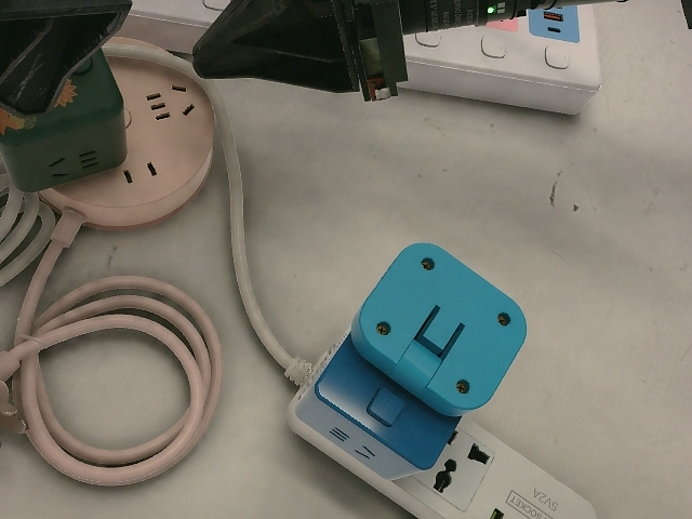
### How far back from the lens is the light blue flat plug @ x=435, y=298? Use centimeters.
33.6 centimeters

### Check if the spot at x=466, y=202 is closer to camera than the spot at x=233, y=39. Yes or no?
no

### Estimate the camera's range to the spot at x=401, y=290. Use centimeters.
33.4 centimeters

### What distance is the spot at x=447, y=24 from the camera at? Use centimeters.
33.7 centimeters

### Give me the range from the camera to the spot at x=653, y=149. Use centimeters.
52.9 centimeters

### What distance separates the spot at x=120, y=364 from the camera? Use centimeters.
40.4 centimeters

### From the camera, how far is the spot at x=447, y=197? Use centimeters.
48.1 centimeters

### Could you tell me how far apart the spot at x=233, y=39 and the light blue flat plug @ x=435, y=298 really are? Use centimeters.
14.9 centimeters

